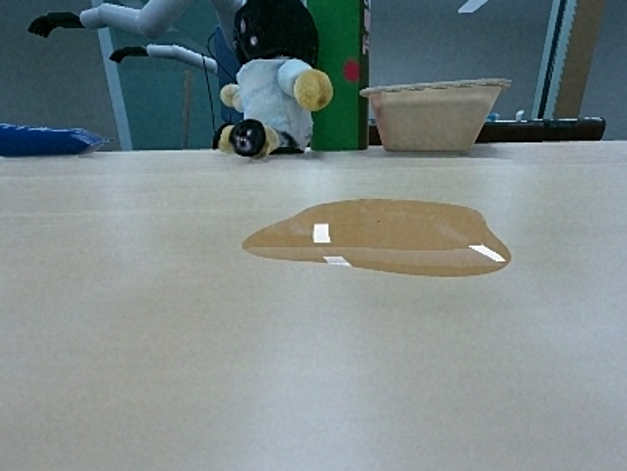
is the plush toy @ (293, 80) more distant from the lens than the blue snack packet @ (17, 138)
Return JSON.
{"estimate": false}
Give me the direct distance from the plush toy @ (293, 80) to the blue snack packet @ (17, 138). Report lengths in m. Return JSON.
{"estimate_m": 0.300}
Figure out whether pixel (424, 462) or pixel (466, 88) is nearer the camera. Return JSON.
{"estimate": "pixel (424, 462)"}
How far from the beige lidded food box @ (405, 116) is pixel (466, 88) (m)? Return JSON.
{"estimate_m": 0.050}
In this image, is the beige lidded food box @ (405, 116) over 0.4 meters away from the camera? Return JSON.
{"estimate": false}
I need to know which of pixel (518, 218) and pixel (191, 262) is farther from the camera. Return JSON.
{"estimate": "pixel (518, 218)"}
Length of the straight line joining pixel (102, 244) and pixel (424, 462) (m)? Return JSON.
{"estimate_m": 0.068}
